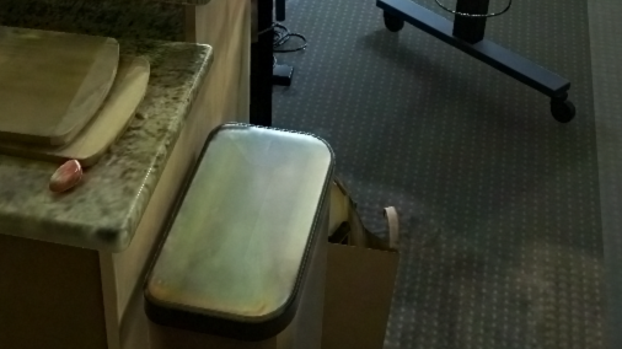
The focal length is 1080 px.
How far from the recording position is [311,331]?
1.91 meters

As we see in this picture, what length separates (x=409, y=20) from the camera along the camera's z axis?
3393 mm

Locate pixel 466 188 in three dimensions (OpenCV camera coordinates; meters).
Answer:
(0.403, 0.036, 2.901)

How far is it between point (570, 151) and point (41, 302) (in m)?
1.85

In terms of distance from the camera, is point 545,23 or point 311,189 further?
point 545,23

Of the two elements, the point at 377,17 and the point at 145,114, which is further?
the point at 377,17

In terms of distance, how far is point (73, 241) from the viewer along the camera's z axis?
4.704 ft

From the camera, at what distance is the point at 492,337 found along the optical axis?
8.160 feet

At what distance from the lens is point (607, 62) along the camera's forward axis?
11.232ft

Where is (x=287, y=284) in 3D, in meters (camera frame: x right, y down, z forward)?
(-0.036, 0.163, 1.616)

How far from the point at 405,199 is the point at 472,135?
1.177 feet

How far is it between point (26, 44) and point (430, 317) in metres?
1.21

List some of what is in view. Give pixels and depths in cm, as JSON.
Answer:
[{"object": "trash can", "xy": [230, 248], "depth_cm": 166.6}, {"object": "wooden cutting board", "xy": [5, 86], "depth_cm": 161.9}]

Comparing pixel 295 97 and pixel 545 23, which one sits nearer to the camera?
pixel 295 97

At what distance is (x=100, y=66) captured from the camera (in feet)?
5.49

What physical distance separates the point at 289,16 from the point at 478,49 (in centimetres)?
67.1

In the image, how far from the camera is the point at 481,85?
10.804 ft

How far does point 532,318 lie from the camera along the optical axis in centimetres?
254.0
